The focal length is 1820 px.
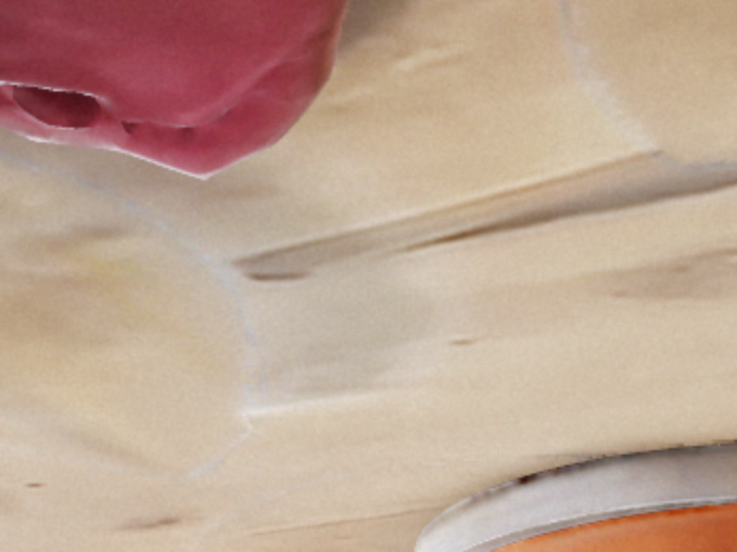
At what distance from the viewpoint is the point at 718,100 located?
0.526 ft

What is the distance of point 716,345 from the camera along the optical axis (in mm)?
212

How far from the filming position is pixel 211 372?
0.218 metres

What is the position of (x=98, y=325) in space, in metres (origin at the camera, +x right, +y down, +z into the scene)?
(-0.030, 0.006, 0.205)

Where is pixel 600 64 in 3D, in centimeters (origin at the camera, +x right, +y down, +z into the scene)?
(2.0, -1.8, 15.5)

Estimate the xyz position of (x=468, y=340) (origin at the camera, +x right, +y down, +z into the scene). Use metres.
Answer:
(0.012, 0.007, 0.210)

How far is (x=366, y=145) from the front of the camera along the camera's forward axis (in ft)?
0.549

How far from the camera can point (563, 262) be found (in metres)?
0.191

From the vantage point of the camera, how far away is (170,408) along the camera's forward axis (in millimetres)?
229

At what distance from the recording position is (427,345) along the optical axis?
21.1cm

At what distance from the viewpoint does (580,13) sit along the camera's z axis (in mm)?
147

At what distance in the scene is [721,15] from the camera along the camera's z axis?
0.485 ft
